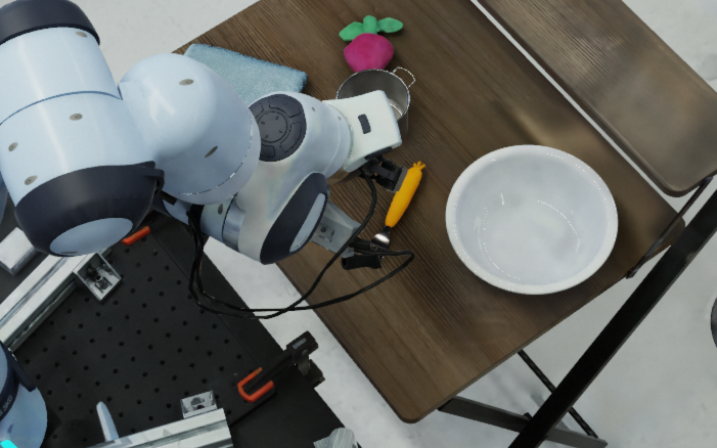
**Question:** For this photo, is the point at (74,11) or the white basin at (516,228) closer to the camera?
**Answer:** point at (74,11)

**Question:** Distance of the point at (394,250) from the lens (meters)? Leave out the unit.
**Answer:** 1.99

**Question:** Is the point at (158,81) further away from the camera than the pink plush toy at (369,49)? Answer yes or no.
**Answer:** No

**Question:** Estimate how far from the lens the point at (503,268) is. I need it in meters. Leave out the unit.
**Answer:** 1.97

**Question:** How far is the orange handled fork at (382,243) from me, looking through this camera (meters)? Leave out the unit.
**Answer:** 2.00

